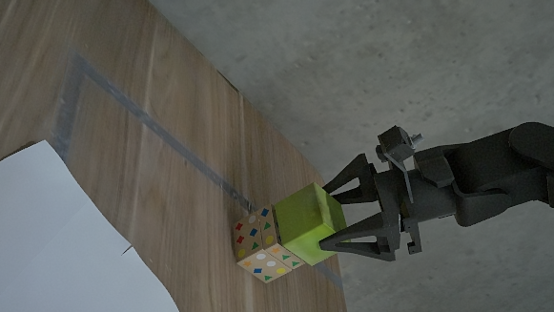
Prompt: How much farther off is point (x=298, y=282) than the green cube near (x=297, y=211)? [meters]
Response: 0.119 m.

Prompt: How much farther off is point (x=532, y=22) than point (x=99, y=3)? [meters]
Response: 0.192 m.

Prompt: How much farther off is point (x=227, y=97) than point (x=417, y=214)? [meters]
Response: 0.236 m.

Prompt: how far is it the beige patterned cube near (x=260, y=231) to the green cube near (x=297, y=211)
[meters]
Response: 0.049 m.

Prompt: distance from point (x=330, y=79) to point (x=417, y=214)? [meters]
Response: 0.341 m.

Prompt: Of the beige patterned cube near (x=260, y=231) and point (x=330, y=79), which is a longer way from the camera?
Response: Point (x=330, y=79).

